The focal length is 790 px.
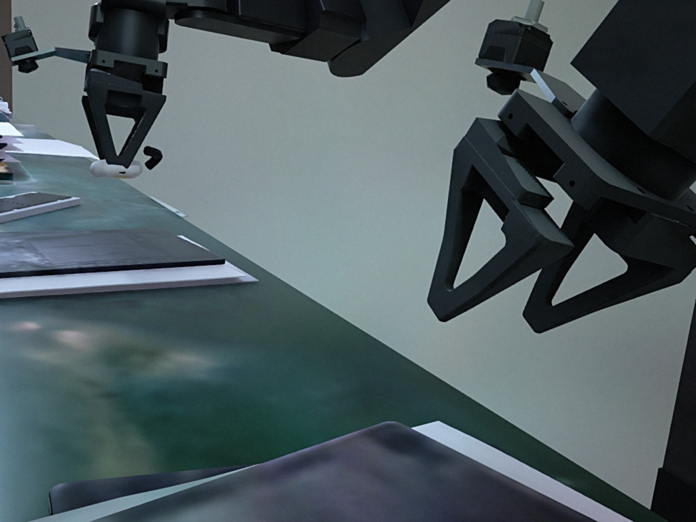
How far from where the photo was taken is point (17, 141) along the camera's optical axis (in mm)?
1270

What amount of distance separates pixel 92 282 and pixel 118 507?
1.181 ft

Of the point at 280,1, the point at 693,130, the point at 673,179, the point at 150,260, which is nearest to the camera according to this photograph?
the point at 693,130

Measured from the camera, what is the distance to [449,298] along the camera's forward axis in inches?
13.99

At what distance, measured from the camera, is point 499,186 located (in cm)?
31.9

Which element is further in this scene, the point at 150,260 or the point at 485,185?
the point at 150,260

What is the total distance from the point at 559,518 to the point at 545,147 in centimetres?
16.0

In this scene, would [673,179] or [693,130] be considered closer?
[693,130]

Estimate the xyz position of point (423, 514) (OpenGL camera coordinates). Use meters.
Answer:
(0.032, -0.107, -0.333)

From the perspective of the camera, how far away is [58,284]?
644 mm

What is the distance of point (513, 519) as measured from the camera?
1.098ft

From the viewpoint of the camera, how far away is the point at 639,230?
322 mm

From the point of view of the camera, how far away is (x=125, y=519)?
311 millimetres

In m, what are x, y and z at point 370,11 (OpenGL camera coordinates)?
(0.026, 0.289, -0.912)

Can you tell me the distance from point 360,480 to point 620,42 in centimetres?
21.6

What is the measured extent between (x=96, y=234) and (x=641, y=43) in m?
0.64

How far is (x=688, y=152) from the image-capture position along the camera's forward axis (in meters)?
0.30
